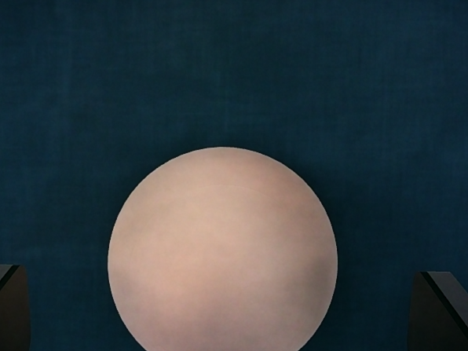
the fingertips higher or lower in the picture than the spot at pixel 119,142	lower
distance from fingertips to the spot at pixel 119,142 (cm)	7.2
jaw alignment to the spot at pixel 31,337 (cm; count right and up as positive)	-6.1, -3.7
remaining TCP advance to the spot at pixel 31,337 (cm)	4.8
